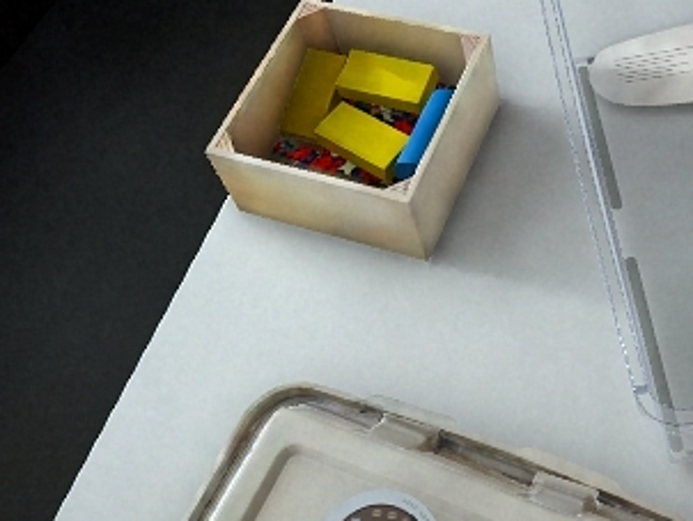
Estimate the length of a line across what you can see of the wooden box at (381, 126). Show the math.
Actual size: about 14.8 cm
Opposite edges: (243, 90), (477, 152)
Size in pixels = sqrt((477 - 243)^2 + (152 - 90)^2) = 242 px
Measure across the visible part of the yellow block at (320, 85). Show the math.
Actual size: about 6.2 cm
Opposite edges: (300, 139), (333, 53)
Size in pixels = sqrt((333 - 300)^2 + (139 - 53)^2) = 92 px
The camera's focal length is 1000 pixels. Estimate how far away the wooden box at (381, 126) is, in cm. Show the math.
Distance = focal length * actual size / size in pixels = 1000 * 14.8 / 242 = 61.2 cm
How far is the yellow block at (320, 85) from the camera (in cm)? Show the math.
Distance = focal length * actual size / size in pixels = 1000 * 6.2 / 92 = 67.4 cm
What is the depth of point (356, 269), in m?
0.598
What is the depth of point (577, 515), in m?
0.443
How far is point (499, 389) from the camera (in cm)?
54.3
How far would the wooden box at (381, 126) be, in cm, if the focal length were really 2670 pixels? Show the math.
Distance = focal length * actual size / size in pixels = 2670 * 14.8 / 242 = 163.3 cm
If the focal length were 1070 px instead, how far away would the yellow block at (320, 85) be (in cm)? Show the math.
Distance = focal length * actual size / size in pixels = 1070 * 6.2 / 92 = 72.1 cm
